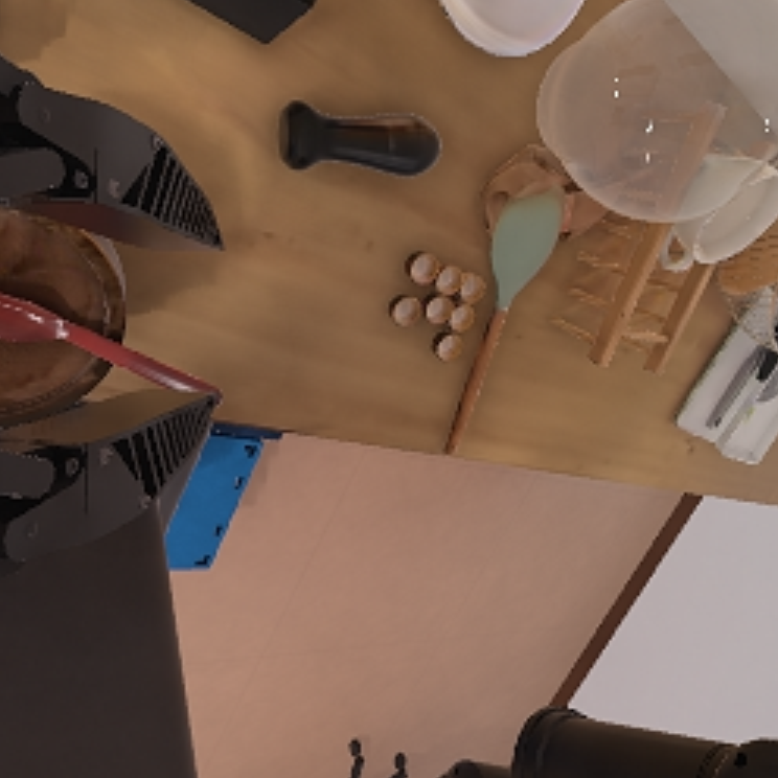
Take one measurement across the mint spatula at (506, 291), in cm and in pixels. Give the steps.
Actual size ≈ 30.0 cm
Endpoints: (452, 454), (539, 194)
Apparent size = √((539 - 452)² + (454 - 194)²) = 274 px
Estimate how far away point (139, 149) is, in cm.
12.9
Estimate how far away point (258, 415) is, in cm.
48.2
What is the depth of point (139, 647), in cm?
33.4
